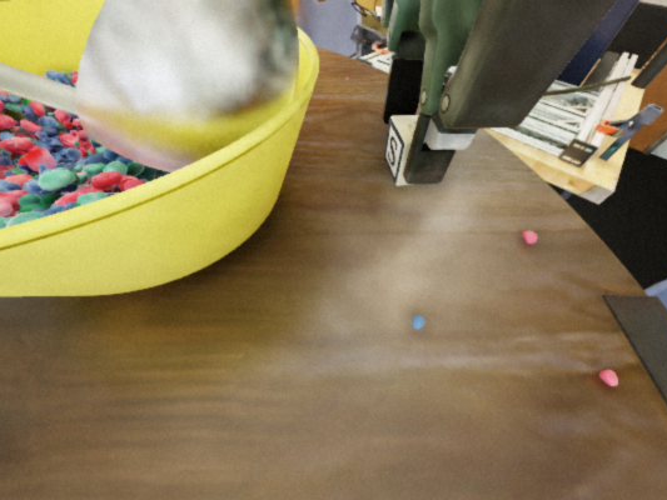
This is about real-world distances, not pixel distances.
Measure the point at (312, 151) to the point at (418, 476), straight line. The straight-line distance between the point at (312, 151) and the point at (418, 476) is 17.6 centimeters.
Tell me how far into the scene the point at (471, 423) sits, measured from the camera. Relative to the camera, the point at (471, 423) sits at a depth of 7.9 centimeters.
Need depth of the point at (265, 445) from the camera. The depth of the point at (265, 445) is 8.1 centimeters.
Which one is more distant from the lens: the point at (418, 476) or the point at (312, 151)? Between the point at (418, 476) and the point at (312, 151), the object deeper in the scene is the point at (312, 151).
Say the depth of the point at (482, 273). From the viewpoint of this photo, the point at (482, 273) is 11.2 centimeters away.
Compare the depth of the point at (459, 5) and the point at (582, 191); which is closer to the camera? In the depth comparison of the point at (459, 5) and the point at (582, 191), the closer one is the point at (459, 5).
Please give distance of the point at (471, 423) from the point at (482, 273). Between the point at (471, 423) and the point at (482, 273), the distance is 6.5 centimeters.
Let me check the distance from the point at (582, 191) to the point at (265, 445). Measured point to point, the point at (582, 191) and the point at (265, 445) are 55.9 centimeters apart.
